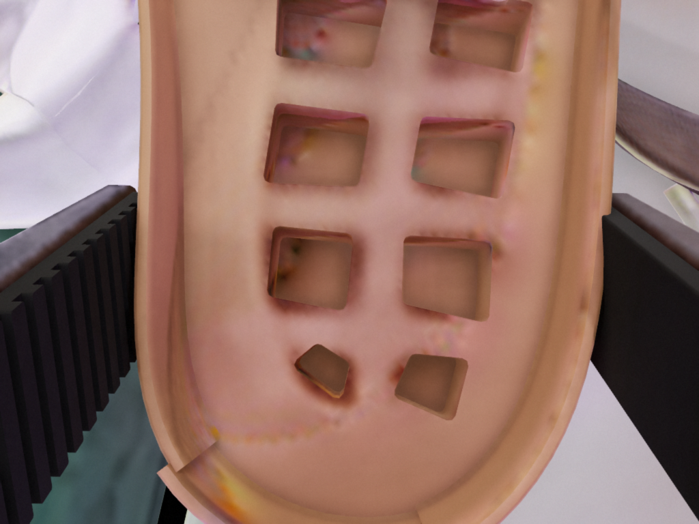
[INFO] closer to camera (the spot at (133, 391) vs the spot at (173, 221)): spot at (173, 221)
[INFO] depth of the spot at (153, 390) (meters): 0.088
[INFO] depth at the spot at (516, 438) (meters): 0.097
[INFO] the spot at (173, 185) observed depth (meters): 0.104
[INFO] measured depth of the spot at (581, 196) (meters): 0.100
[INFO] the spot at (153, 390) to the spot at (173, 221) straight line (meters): 0.027
